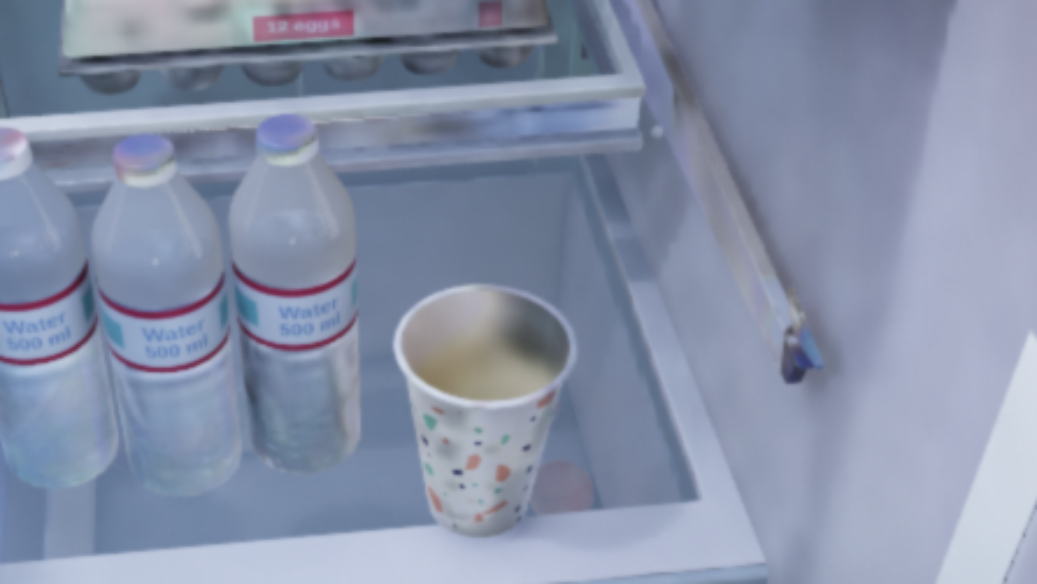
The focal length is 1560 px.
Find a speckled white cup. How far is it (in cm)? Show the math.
Pixel: (489, 392)
Opposite edges: (472, 283), (523, 516)
Apparent span = √((523 − 472)² + (516 − 283)²) = 239 px
True span ≈ 12.5 cm
Depth = focal length × true span / apparent span = 1560 × 12.5 / 239 = 81.6 cm
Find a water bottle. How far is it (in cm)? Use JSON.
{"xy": [38, 392], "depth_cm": 79.1}
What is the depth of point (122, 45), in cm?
77.8
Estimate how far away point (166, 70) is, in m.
0.800
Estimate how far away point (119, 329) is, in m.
0.761
